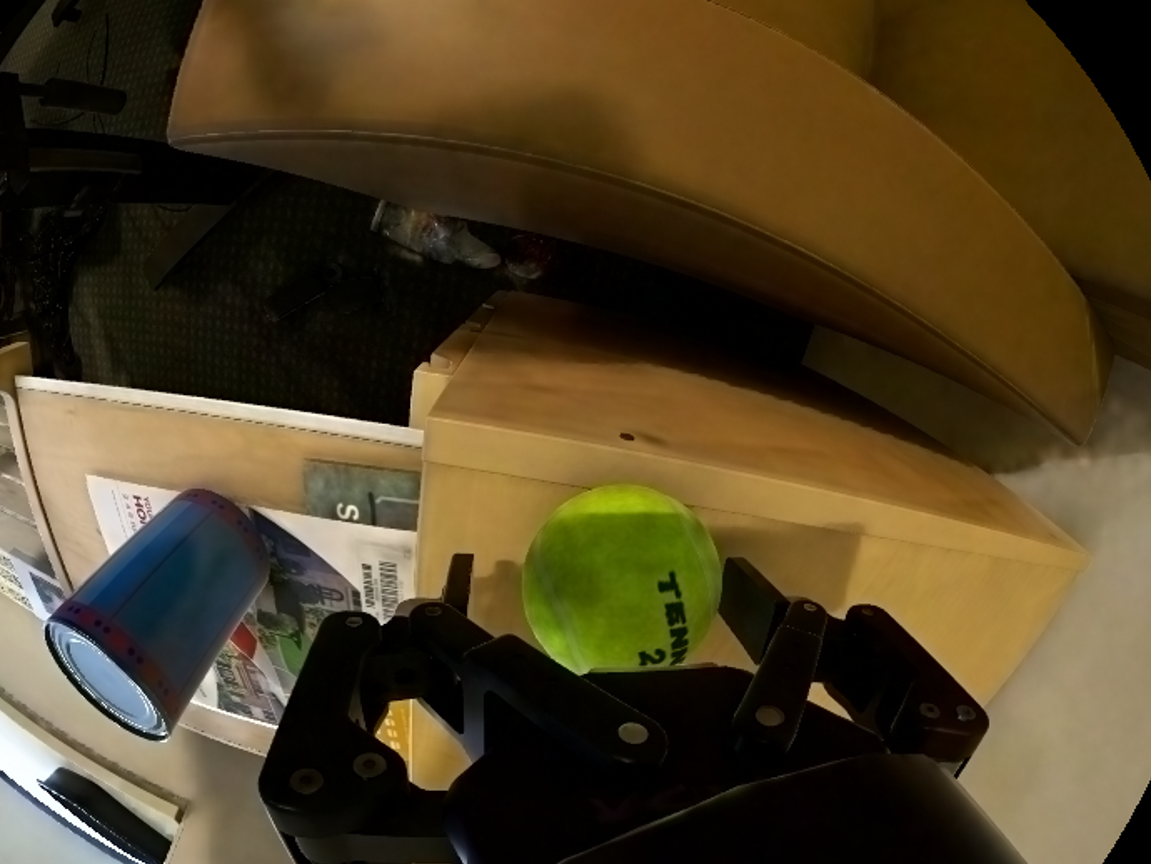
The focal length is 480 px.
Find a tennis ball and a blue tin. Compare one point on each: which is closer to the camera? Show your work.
Tennis ball: pixel (591, 582), depth ≈ 12.5 cm
Blue tin: pixel (182, 557), depth ≈ 17.3 cm
Compare the depths: 12.5 < 17.3
Closer to the camera: tennis ball
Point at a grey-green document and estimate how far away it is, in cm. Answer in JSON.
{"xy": [394, 501], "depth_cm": 21.7}
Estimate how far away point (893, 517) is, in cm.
17.7
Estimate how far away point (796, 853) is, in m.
0.027
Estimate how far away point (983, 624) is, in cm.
22.3
